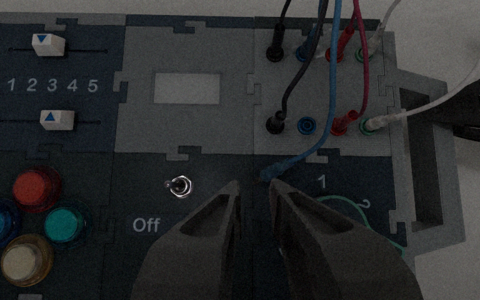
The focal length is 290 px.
**Is the red wire at (357, 12) sitting left or right of the fingertips?
A) left
B) right**
B)

**I want to touch the blue wire at (334, 50). How should I move, in my own frame?
A) left 0.03 metres, then up 0.06 metres, then forward 0.01 metres
B) left 0.03 metres, then down 0.06 metres, then forward 0.01 metres
C) right 0.03 metres, then down 0.06 metres, then forward 0.01 metres
D) right 0.03 metres, then up 0.06 metres, then forward 0.01 metres**
D)

**What forward advance puts the fingertips level with the red wire at (357, 12)?
A) 0.03 metres
B) 0.09 metres
C) 0.06 metres**
A)

**Which is closer to your fingertips, the black wire plug at (277, 44) or the white wire plug at (372, 44)?
A) the white wire plug
B) the black wire plug**
B)

**How much lateral travel brings the tool tip in line with the white wire at (474, 71)?
A) left 0.11 metres
B) right 0.11 metres**
B)

